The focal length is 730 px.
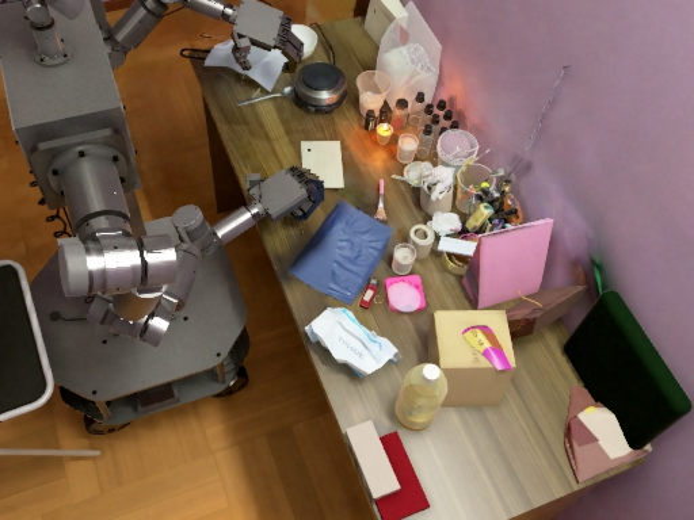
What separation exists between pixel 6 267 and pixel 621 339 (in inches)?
59.21

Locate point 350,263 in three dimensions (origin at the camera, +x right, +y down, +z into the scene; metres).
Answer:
(0.008, 0.008, 1.747)

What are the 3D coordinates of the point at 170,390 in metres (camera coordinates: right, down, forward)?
(-0.477, 0.353, 1.980)

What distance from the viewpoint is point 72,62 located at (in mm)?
1274

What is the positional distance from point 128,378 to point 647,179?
1.335 meters

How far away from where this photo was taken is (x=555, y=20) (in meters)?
1.421

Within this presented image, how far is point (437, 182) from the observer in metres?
1.806

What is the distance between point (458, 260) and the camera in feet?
5.843

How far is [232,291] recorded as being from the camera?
2.066m

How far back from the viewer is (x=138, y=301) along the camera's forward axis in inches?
49.82

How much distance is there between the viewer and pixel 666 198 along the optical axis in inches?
50.00

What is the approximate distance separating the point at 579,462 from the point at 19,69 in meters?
1.304

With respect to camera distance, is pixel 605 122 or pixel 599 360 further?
pixel 599 360

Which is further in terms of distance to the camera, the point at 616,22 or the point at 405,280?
the point at 405,280

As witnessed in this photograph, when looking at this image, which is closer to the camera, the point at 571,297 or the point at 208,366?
the point at 571,297

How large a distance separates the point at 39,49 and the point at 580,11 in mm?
961

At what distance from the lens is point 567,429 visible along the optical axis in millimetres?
1546
